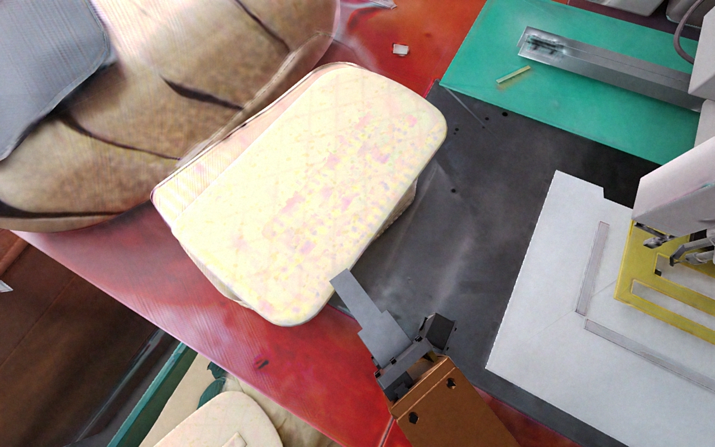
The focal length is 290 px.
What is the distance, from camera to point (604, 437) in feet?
1.025

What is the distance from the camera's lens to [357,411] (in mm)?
330

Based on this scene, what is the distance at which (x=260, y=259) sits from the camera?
0.262 metres

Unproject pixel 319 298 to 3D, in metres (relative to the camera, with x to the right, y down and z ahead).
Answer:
(-0.032, 0.065, 0.248)

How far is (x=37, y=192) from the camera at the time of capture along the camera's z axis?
31.8 cm

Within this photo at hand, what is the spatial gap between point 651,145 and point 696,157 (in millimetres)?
271

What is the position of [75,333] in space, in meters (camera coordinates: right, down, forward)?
(-0.676, 0.265, 0.691)

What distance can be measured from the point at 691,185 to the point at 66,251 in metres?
0.707

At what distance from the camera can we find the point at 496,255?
0.387 m

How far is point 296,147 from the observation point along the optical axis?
304mm

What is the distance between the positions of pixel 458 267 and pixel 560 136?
0.899 feet

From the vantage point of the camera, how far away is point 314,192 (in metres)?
0.284

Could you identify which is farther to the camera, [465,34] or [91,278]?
[465,34]

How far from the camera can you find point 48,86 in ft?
0.918

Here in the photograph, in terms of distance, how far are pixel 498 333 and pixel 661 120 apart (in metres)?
0.433

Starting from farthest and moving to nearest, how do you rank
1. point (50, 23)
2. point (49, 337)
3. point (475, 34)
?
point (49, 337), point (475, 34), point (50, 23)

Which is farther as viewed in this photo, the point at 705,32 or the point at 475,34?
the point at 475,34
